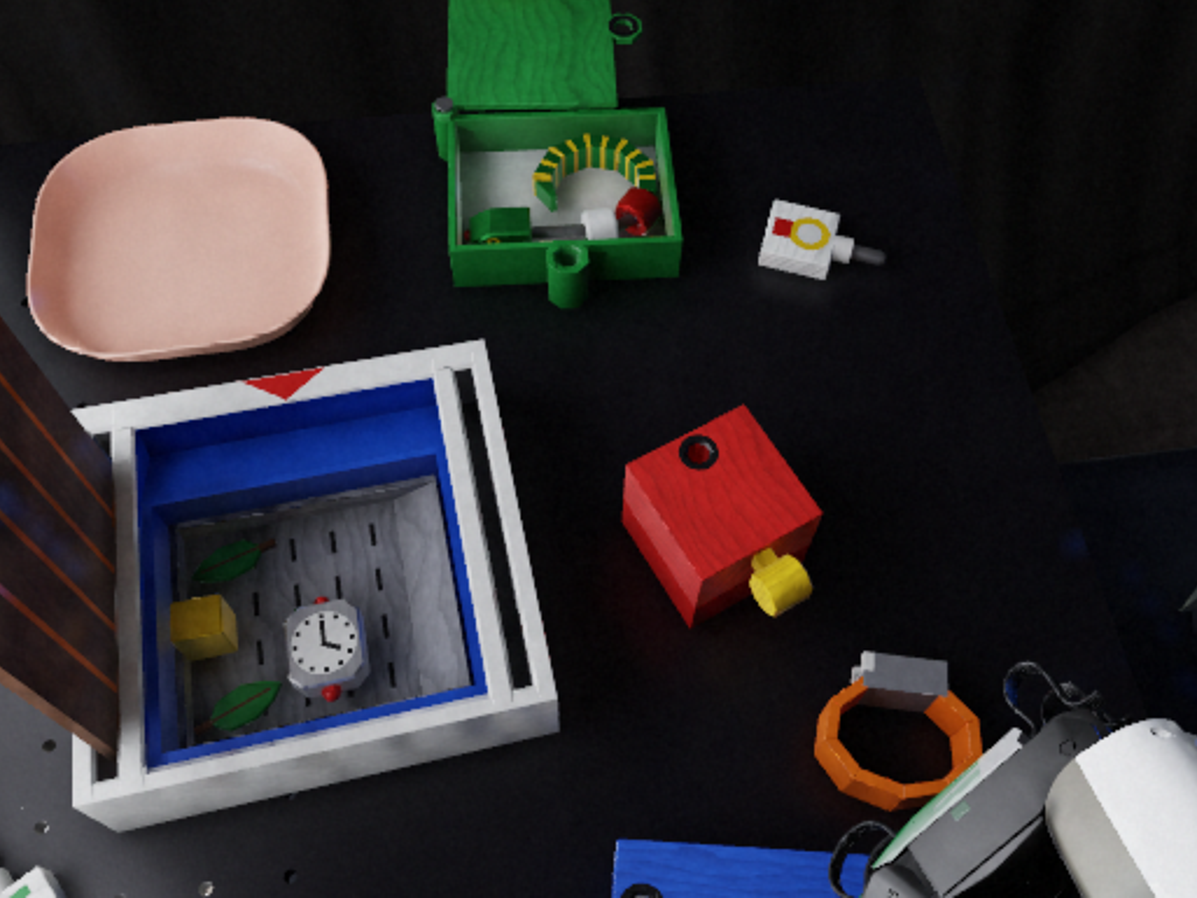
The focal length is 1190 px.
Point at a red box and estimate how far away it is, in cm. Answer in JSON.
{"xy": [705, 556], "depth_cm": 45.0}
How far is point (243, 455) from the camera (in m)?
0.484
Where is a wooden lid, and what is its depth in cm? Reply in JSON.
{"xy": [15, 614], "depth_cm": 34.9}
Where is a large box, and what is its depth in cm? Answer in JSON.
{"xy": [162, 446], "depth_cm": 48.6}
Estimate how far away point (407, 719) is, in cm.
42.1
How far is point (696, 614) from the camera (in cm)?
47.8
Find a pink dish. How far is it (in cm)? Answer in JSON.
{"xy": [127, 232], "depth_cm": 57.5}
